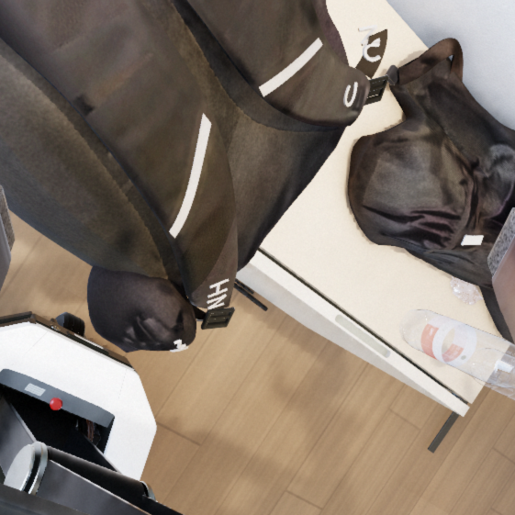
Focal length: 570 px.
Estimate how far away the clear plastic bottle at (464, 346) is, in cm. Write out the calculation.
Real size ≈ 5.8 cm
Endpoints: (456, 368), (473, 327)
Size in pixels = √((473 - 456)² + (368 - 327)²) = 44 px
Depth = focal length × real size / size in pixels = 570 × 5.8 / 44 = 75.1 cm
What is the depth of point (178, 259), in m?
0.45
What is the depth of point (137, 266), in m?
0.51
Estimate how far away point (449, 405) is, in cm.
90.4
